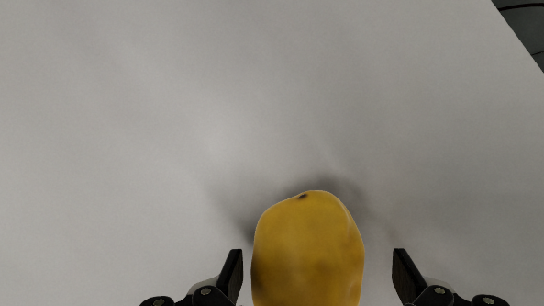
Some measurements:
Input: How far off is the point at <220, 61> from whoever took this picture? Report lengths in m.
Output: 0.200
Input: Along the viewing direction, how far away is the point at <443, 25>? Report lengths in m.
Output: 0.186
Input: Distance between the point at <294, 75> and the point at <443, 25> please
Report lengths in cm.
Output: 9.4
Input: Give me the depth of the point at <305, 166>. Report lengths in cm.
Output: 20.8
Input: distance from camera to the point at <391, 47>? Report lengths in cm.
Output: 19.0
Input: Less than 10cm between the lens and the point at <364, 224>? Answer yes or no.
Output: no
